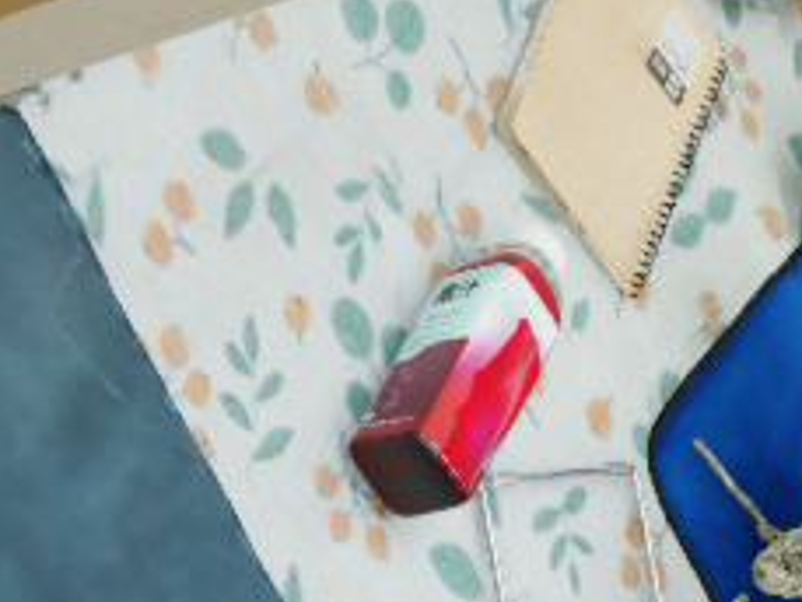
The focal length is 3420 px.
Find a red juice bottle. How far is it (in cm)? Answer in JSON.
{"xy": [471, 327], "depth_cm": 181.8}
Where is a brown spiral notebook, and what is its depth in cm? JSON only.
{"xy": [625, 50], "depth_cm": 207.0}
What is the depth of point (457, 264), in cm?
190.6
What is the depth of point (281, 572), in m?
1.737
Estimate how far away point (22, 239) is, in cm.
164.3
